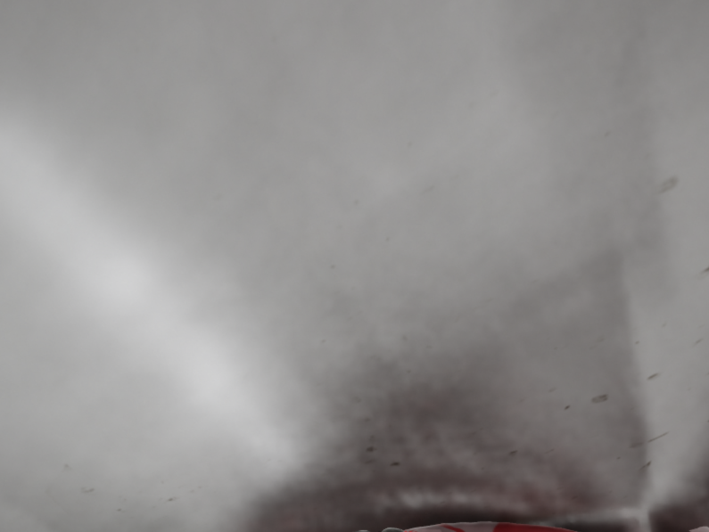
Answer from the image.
camera depth of the spot at pixel (216, 470) ... 211 millimeters
measured distance the spot at pixel (306, 6) to the spot at pixel (50, 157) ... 81 millimeters
the spot at pixel (120, 490) vs the spot at pixel (306, 6) nearer camera ... the spot at pixel (306, 6)
